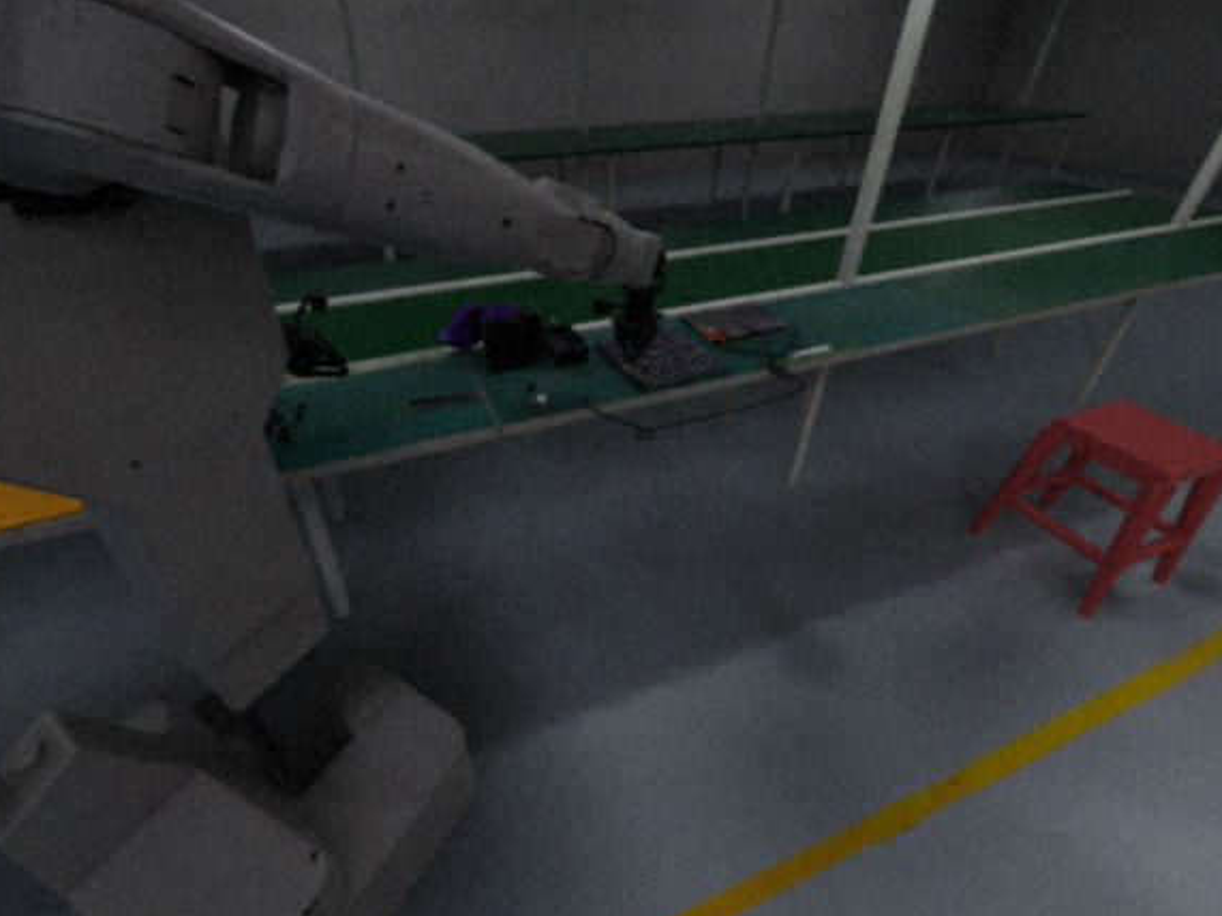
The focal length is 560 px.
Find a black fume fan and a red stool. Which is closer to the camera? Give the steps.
Black fume fan: pixel (525, 343), depth ≈ 119.3 cm
Red stool: pixel (1210, 465), depth ≈ 136.9 cm
Comparison: 119.3 < 136.9
Closer to the camera: black fume fan
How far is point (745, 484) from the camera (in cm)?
199.0
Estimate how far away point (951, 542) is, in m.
1.753
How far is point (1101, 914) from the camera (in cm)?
101.0
